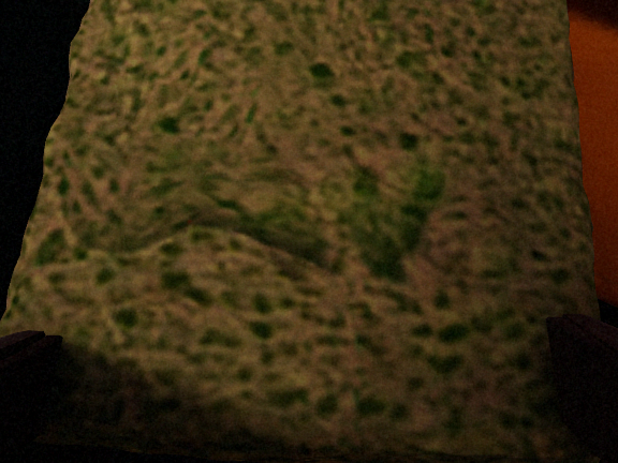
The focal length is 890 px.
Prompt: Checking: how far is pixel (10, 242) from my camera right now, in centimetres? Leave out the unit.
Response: 31.1

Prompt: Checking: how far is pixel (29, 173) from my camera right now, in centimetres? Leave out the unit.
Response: 32.9

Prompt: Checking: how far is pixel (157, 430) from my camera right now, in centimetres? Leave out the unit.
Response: 9.6

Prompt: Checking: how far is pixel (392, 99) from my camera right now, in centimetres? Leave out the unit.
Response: 11.8

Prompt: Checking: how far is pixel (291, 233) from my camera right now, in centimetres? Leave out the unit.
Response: 10.8

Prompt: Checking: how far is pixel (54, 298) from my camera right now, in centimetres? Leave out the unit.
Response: 10.4

